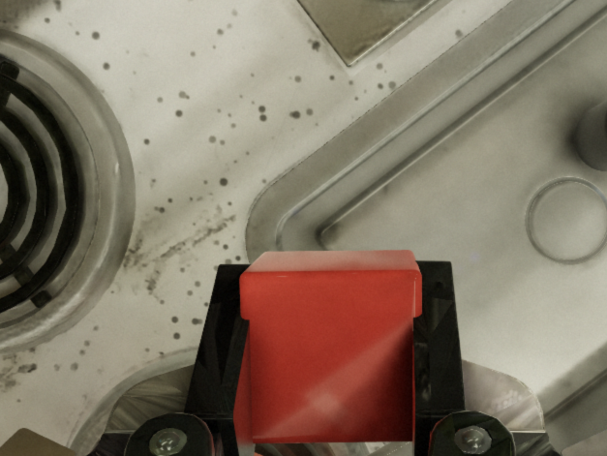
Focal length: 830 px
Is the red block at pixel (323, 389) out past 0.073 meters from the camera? yep
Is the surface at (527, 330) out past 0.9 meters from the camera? nope
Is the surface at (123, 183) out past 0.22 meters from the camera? yep
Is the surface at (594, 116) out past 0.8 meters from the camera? nope
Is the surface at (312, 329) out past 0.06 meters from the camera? yep
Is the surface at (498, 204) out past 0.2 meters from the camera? yep
